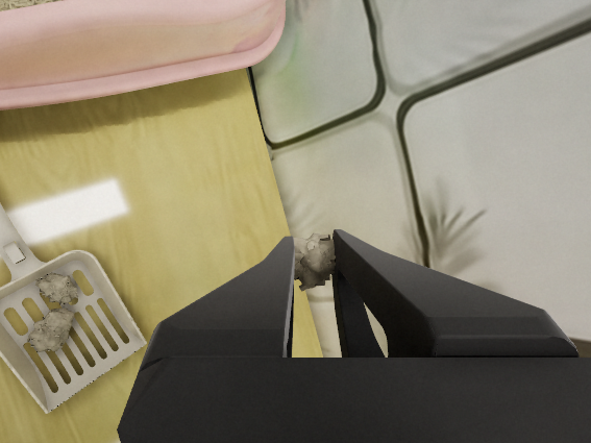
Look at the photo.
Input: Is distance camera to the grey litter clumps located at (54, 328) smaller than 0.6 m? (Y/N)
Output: Y.
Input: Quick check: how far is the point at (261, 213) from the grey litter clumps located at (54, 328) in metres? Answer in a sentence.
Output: From the point at (261, 213) to the grey litter clumps located at (54, 328) it is 0.244 m.
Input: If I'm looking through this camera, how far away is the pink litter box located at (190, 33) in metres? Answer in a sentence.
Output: The estimated depth of the pink litter box located at (190, 33) from the camera is 0.301 m.
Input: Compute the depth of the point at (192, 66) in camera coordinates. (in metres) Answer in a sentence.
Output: From the viewpoint of this photo, the point at (192, 66) is 0.344 m away.
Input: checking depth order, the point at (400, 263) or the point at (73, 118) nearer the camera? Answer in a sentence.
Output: Between the point at (400, 263) and the point at (73, 118), the one more in the foreground is the point at (400, 263).
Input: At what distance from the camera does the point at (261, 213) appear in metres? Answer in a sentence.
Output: From the lens, the point at (261, 213) is about 0.484 m away.
